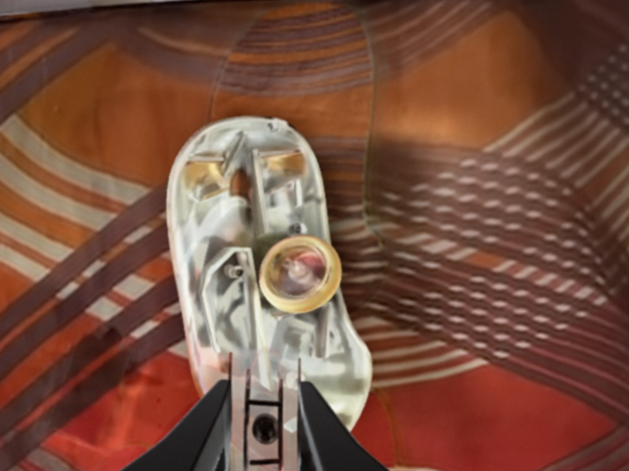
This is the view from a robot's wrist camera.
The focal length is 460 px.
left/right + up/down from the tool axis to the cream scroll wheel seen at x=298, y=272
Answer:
0.4 inches to the right, 0.7 inches up
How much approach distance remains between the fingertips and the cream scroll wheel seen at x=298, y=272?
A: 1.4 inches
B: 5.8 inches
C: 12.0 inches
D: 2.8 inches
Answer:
A: 1.4 inches
